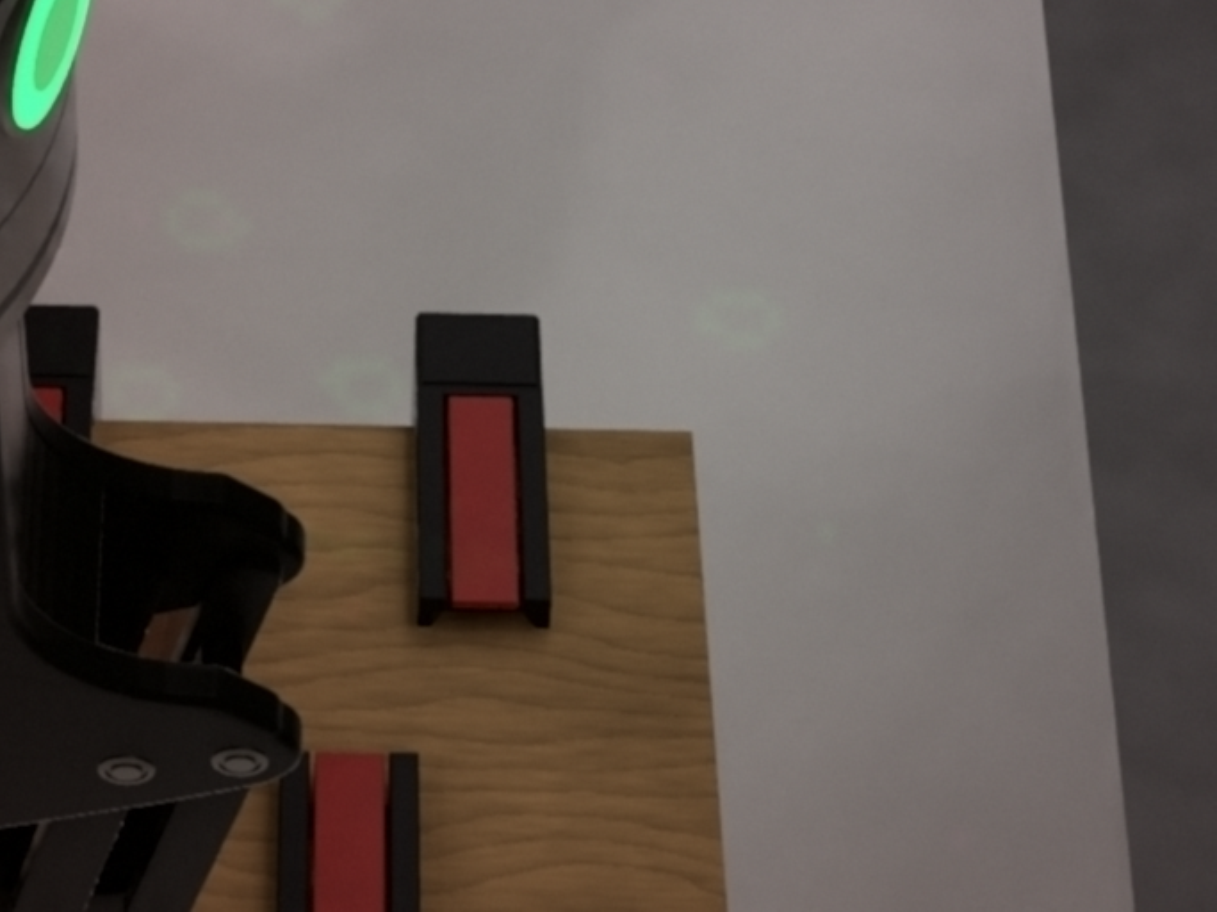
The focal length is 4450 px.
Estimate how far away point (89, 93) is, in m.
0.740
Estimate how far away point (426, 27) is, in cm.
75.7
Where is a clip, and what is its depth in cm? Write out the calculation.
Pixel: (469, 385)
Edges: (417, 472), (546, 468)
Apparent size = √((546 - 417)² + (472 - 468)²) = 129 px
Physical size ≈ 1.6 cm
Distance from the camera = focal length × physical size / apparent size = 4450 × 1.6 / 129 = 55.2 cm
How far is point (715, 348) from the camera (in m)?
0.702
